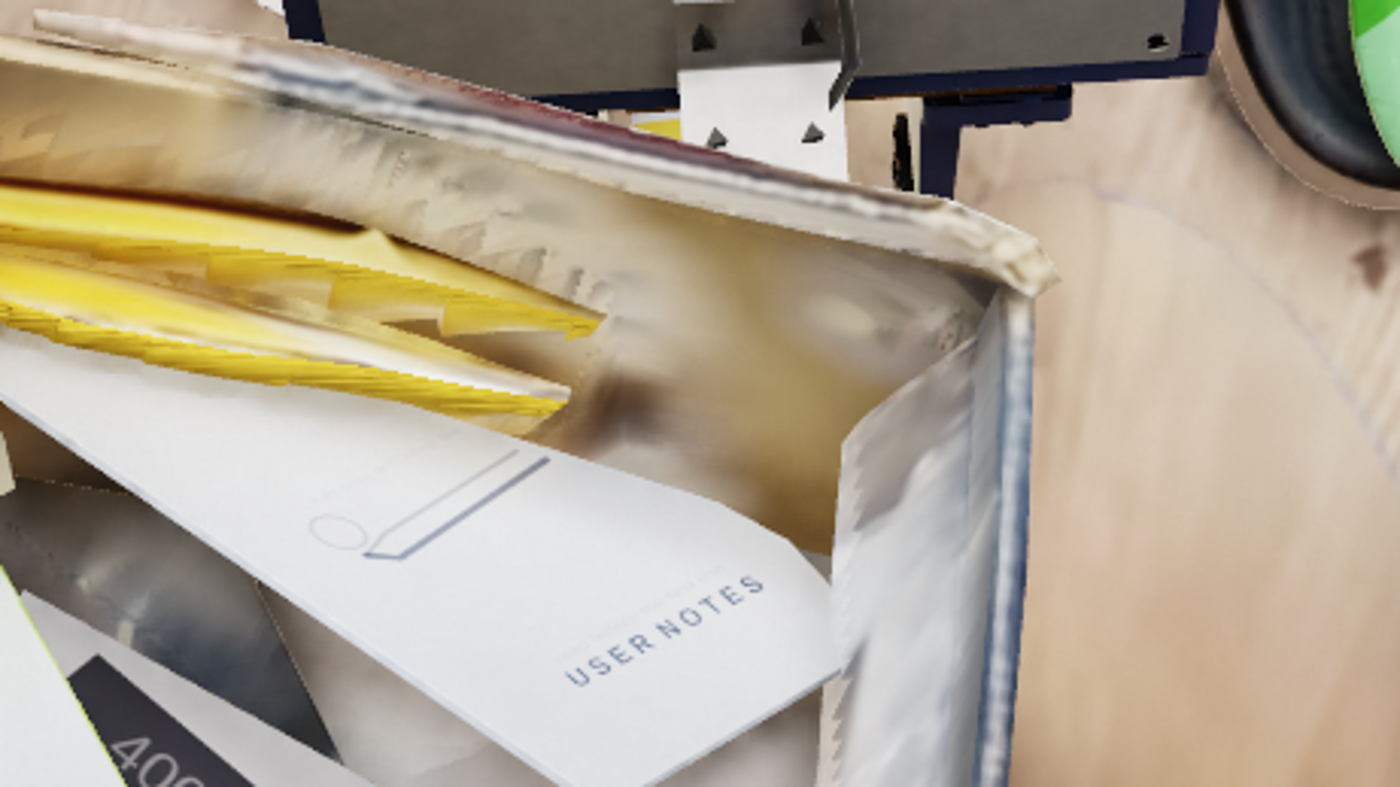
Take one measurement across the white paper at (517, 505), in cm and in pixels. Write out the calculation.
Physical size ≈ 14.5 cm
Opposite edges: (39, 176), (797, 698)
Apparent size = √((797 − 39)² + (698 − 176)²) = 920 px
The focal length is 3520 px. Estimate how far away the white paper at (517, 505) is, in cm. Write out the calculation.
Depth = focal length × physical size ÷ apparent size = 3520 × 14.5 ÷ 920 = 55.5 cm
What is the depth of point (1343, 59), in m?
0.700
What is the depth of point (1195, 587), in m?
0.706
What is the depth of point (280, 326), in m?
0.572
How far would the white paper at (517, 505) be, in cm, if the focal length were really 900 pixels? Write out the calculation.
Depth = focal length × physical size ÷ apparent size = 900 × 14.5 ÷ 920 = 14.2 cm
